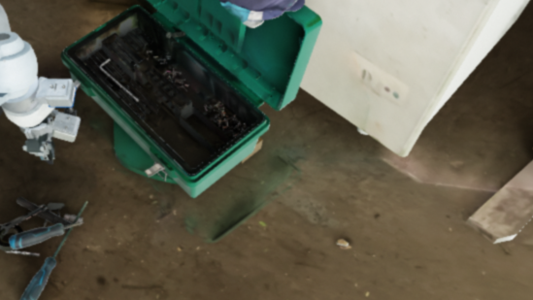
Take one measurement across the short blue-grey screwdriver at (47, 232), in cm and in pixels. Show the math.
Physical span ≈ 15.5 cm
Endpoints: (9, 243), (83, 222)
Span in pixels = √((83 - 9)² + (243 - 222)²) = 77 px
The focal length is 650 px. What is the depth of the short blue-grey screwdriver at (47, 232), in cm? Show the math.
Depth = focal length × physical span / span in pixels = 650 × 15.5 / 77 = 130.8 cm
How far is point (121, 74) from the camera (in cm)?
149.1
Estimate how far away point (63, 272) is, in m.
1.336
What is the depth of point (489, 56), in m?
1.710
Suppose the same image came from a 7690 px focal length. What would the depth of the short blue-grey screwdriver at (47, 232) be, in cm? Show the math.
Depth = focal length × physical span / span in pixels = 7690 × 15.5 / 77 = 1548.0 cm
